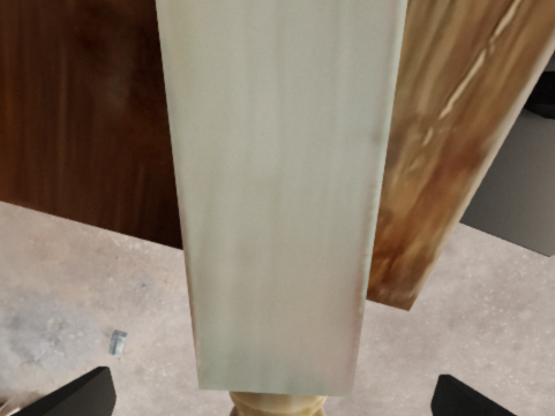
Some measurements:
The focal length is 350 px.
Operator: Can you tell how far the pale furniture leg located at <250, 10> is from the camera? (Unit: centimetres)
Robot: It's about 10.3cm away.
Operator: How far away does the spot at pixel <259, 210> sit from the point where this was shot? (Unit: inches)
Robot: That's 4.6in.
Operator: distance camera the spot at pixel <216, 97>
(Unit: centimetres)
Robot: About 10.9cm.
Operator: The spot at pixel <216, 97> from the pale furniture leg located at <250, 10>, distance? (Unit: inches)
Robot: About 0.9in, straight-line.
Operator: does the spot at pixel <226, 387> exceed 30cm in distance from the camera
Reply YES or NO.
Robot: NO.
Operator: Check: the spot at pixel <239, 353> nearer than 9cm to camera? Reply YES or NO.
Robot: NO.
